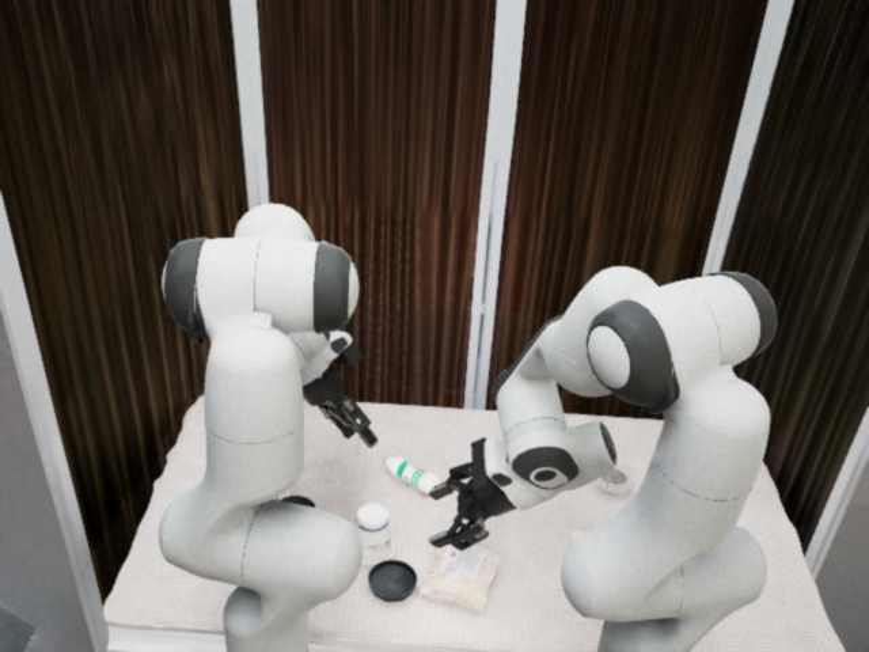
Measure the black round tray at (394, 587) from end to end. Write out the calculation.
Actual span ≈ 8.2 cm
Endpoints: (368, 581), (416, 581)
Span in pixels = 416 - 368 = 48 px
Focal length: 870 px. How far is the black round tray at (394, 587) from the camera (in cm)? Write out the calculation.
Depth = focal length · actual span / span in pixels = 870 · 8.2 / 48 = 148.6 cm
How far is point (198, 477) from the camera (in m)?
1.653
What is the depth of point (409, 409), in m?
1.870
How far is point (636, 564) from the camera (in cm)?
99.3
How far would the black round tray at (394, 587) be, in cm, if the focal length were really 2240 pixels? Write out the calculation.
Depth = focal length · actual span / span in pixels = 2240 · 8.2 / 48 = 382.7 cm
